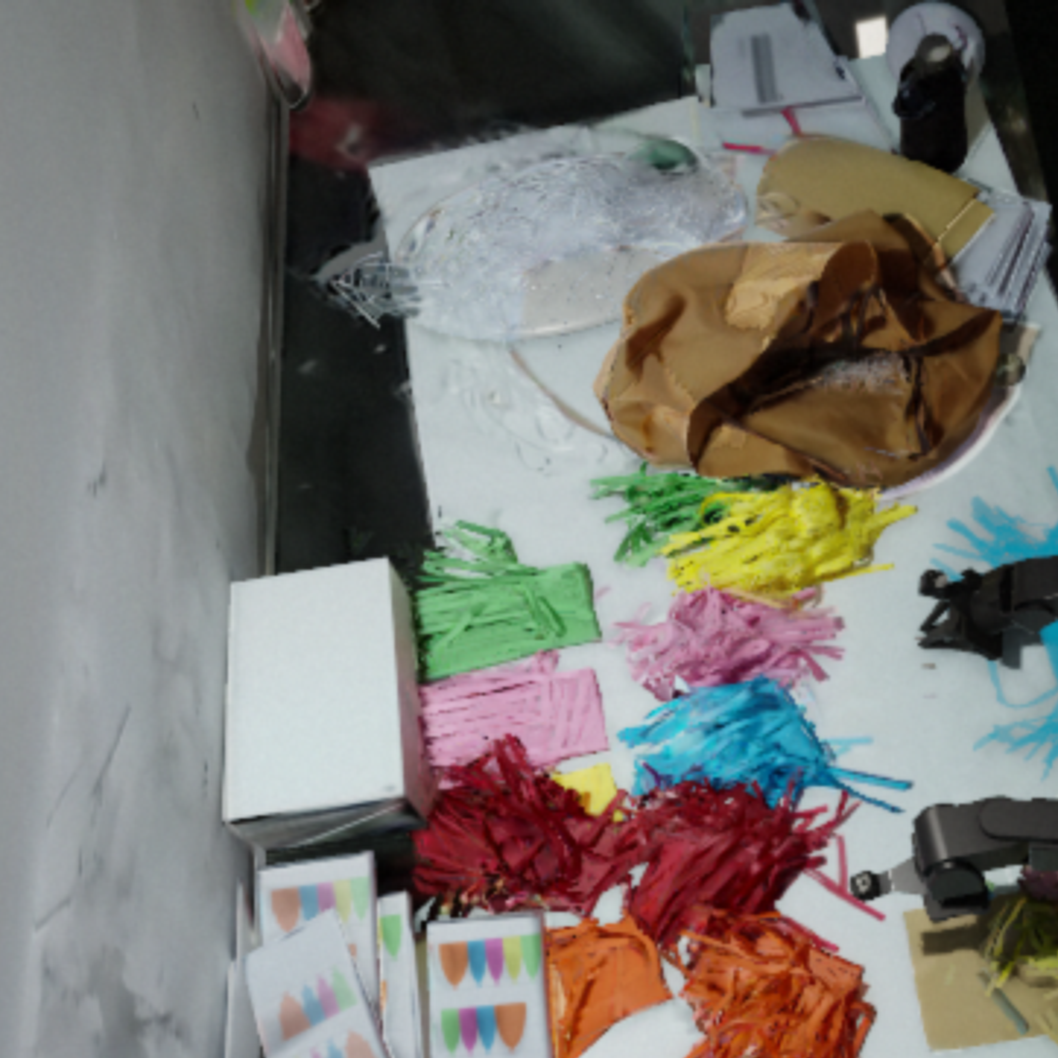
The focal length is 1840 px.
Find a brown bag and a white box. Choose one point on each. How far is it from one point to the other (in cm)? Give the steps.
Brown bag: at (755, 393), depth ~ 249.6 cm
White box: at (349, 659), depth ~ 235.8 cm
Gap across the image ~ 65.5 cm
Depth gap = 249.6 - 235.8 = 13.8 cm
Straight-line distance = sqrt(gap across the image**2 + depth gap**2) = sqrt(65.5**2 + 13.8**2) = 66.9 cm
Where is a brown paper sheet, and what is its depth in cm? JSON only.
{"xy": [942, 942], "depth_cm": 213.9}
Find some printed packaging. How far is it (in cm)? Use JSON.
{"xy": [337, 889], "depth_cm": 227.5}
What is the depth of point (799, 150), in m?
2.709
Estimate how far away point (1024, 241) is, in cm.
254.1
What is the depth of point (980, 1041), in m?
2.076
